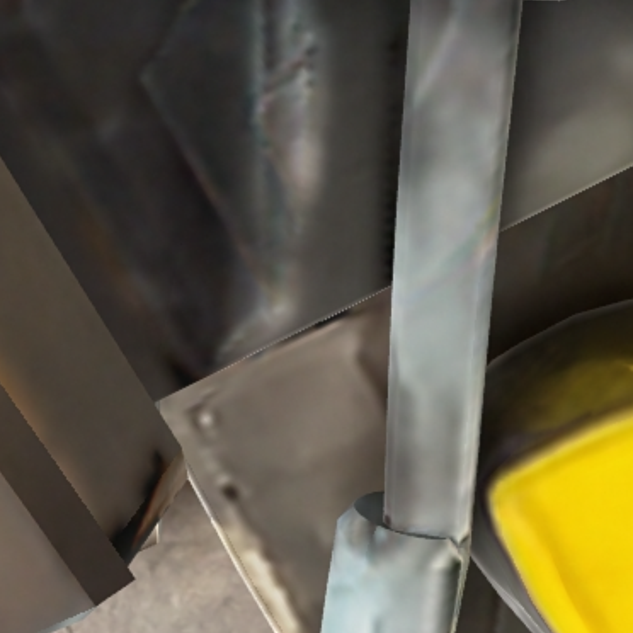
Operator: Find the distance between the point at column 487, row 232 and the camera. Use inches.
Robot: 6.4 in.
Operator: What distance is the point at column 465, row 601 from the camera at in inches?
Robot: 9.9 in.
Operator: How far is the point at column 599, row 247 from where the picture was taken in inches?
Robot: 8.8 in.
